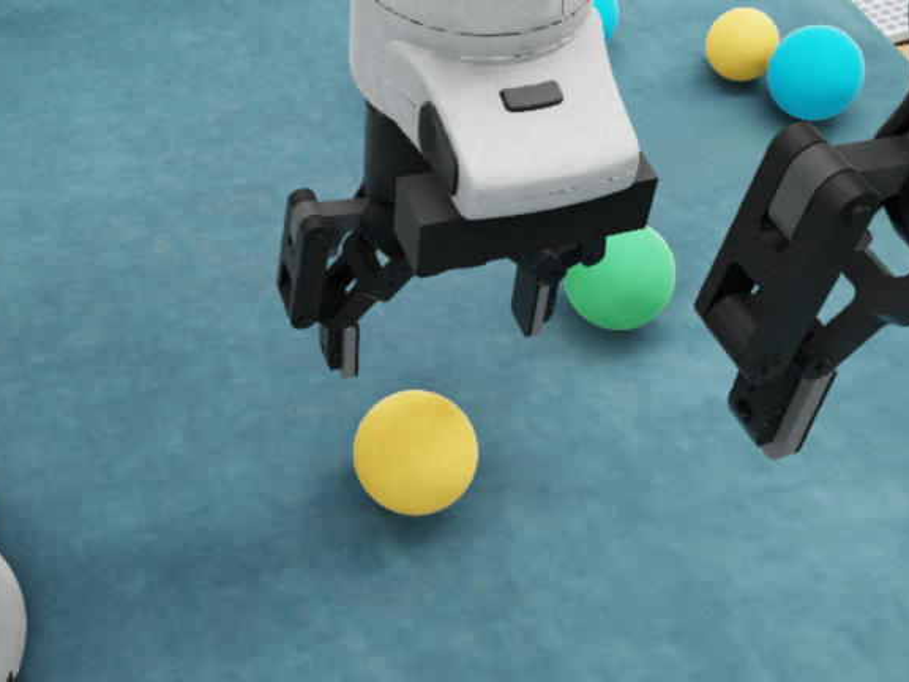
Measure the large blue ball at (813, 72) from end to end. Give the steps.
Physical span ~ 6.2 cm
Edges: (766, 72), (864, 72)
Span in the image = 864 - 766 = 98 px
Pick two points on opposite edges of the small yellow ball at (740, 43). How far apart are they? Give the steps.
Physical span ~ 4.9 cm
Edges: (725, 77), (757, 9)
Span in the image = sqrt((757 - 725)**2 + (77 - 9)**2) = 75 px
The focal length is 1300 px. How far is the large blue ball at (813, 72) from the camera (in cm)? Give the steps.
Depth = focal length * physical span / span in the image = 1300 * 6.2 / 98 = 82.2 cm
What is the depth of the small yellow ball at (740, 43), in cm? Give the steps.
Depth = focal length * physical span / span in the image = 1300 * 4.9 / 75 = 84.9 cm
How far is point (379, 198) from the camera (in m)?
0.524
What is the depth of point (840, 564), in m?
0.660
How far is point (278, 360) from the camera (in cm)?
72.6
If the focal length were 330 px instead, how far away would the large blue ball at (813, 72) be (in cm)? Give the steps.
Depth = focal length * physical span / span in the image = 330 * 6.2 / 98 = 20.9 cm
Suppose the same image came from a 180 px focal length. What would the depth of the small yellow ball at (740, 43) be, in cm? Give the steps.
Depth = focal length * physical span / span in the image = 180 * 4.9 / 75 = 11.8 cm
